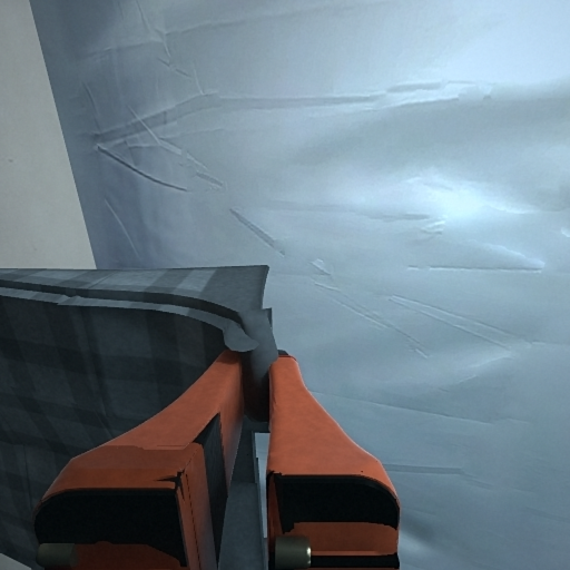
distant one of pixel (x=195, y=457), pixel (x=254, y=156): Pixel (x=254, y=156)
depth of pixel (x=465, y=400): 58.7 cm
pixel (x=286, y=302) camera range: 62.2 cm
